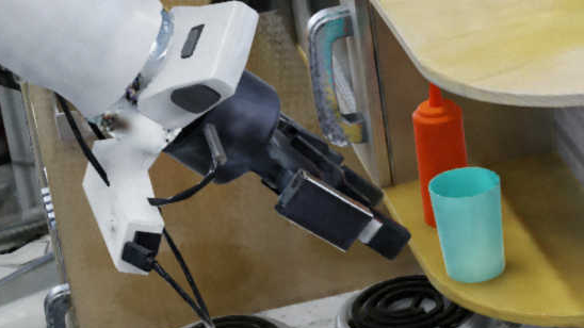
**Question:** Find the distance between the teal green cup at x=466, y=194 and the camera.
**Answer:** Roughly 1.76 m.

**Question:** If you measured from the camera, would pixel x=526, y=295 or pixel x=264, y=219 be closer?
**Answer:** It looks like pixel x=526, y=295 is nearer.

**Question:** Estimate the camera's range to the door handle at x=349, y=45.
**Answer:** 1.90 m or so.

